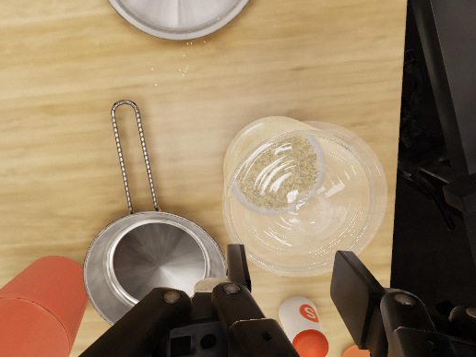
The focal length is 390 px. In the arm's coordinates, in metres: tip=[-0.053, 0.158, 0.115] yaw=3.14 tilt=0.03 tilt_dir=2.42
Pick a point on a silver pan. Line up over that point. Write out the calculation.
Silver pan: pixel (177, 260)
Where the gripper would land: (267, 217)
Gap right in the image ≈ -0.057 m
Gap up in the image ≈ -0.081 m
Image right, in the arm's axes = (cos(yaw), sin(yaw)) = (cos(3.14), sin(3.14)) = (-1.000, 0.002)
Image up, in the arm's axes = (-sin(yaw), cos(yaw)) = (-0.002, -1.000)
Move = gap right × image right + gap up × image up = -0.057 × (-1.000, 0.002) + (-0.081) × (-0.002, -1.000) = (0.057, 0.081) m
Target = tip + move = (-0.053, 0.158) + (0.057, 0.081) = (0.004, 0.239) m
Distance to move = √(0.057² + 0.081²) = 0.099 m
Already lined up (within 0.02 m)? 0.099 ≥ 0.02, so no
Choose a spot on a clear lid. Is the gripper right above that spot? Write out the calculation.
Clear lid: pixel (315, 173)
Where the gripper would land: (267, 217)
Gap right in the image ≈ 0.023 m
Gap up in the image ≈ 0.027 m
Image right, in the arm's axes = (cos(yaw), sin(yaw)) = (cos(3.14), sin(3.14)) = (-1.000, 0.002)
Image up, in the arm's axes = (-sin(yaw), cos(yaw)) = (-0.002, -1.000)
Move = gap right × image right + gap up × image up = 0.023 × (-1.000, 0.002) + 0.027 × (-0.002, -1.000) = (-0.023, -0.027) m
Target = tip + move = (-0.053, 0.158) + (-0.023, -0.027) = (-0.076, 0.131) m
Distance to move = √((-0.023)² + (-0.027)²) = 0.035 m
Lined up (within 0.02 m)? 0.035 ≥ 0.02, so no
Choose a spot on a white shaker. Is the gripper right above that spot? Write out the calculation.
White shaker: pixel (298, 323)
Where the gripper would land: (267, 217)
Gap right in the image ≈ 0.046 m
Gap up in the image ≈ -0.116 m
Image right, in the arm's axes = (cos(yaw), sin(yaw)) = (cos(3.14), sin(3.14)) = (-1.000, 0.002)
Image up, in the arm's axes = (-sin(yaw), cos(yaw)) = (-0.002, -1.000)
Move = gap right × image right + gap up × image up = 0.046 × (-1.000, 0.002) + (-0.116) × (-0.002, -1.000) = (-0.046, 0.116) m
Target = tip + move = (-0.053, 0.158) + (-0.046, 0.116) = (-0.099, 0.274) m
Distance to move = √((-0.046)² + 0.116²) = 0.125 m
Lined up (within 0.02 m)? 0.125 ≥ 0.02, so no
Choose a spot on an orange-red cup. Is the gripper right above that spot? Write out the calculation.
Orange-red cup: pixel (6, 345)
Where the gripper would land: (267, 217)
Gap right in the image ≈ -0.189 m
Gap up in the image ≈ -0.136 m
Image right, in the arm's axes = (cos(yaw), sin(yaw)) = (cos(3.14), sin(3.14)) = (-1.000, 0.002)
Image up, in the arm's axes = (-sin(yaw), cos(yaw)) = (-0.002, -1.000)
Move = gap right × image right + gap up × image up = -0.189 × (-1.000, 0.002) + (-0.136) × (-0.002, -1.000) = (0.189, 0.136) m
Target = tip + move = (-0.053, 0.158) + (0.189, 0.136) = (0.136, 0.294) m
Distance to move = √(0.189² + 0.136²) = 0.233 m
Lined up (within 0.02 m)? 0.233 ≥ 0.02, so no
